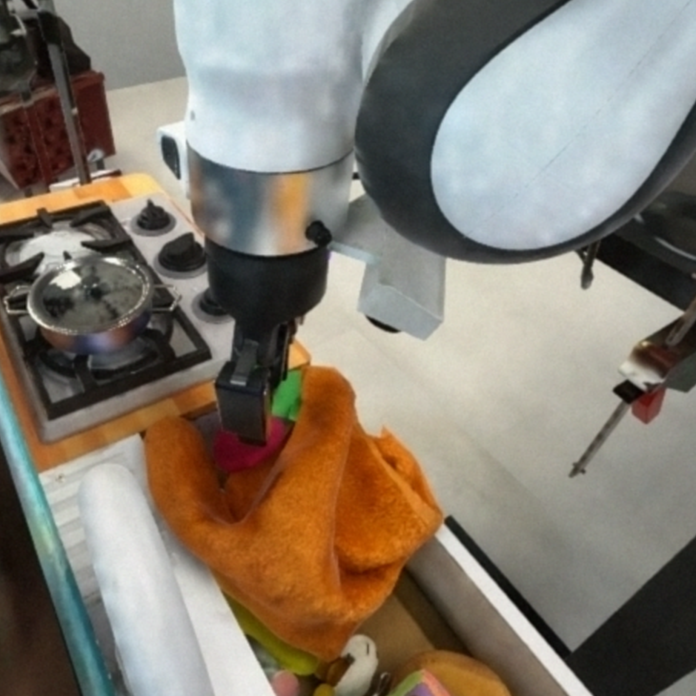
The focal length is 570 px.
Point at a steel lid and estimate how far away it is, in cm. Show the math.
Position in the image: (86, 292)
Endpoints: (27, 303), (153, 282)
Apparent size = sqrt((153 - 27)^2 + (303 - 282)^2) = 128 px
Real size ≈ 9.8 cm
Depth = focal length * real size / apparent size = 570 * 9.8 / 128 = 43.6 cm
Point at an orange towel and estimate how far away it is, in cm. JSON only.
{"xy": [297, 524], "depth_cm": 34.3}
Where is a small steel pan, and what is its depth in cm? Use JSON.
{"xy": [109, 341], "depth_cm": 44.7}
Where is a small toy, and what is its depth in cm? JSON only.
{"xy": [343, 681], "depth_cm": 37.7}
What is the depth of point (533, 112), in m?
0.150
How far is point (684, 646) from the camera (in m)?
0.609
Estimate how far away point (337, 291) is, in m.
1.492
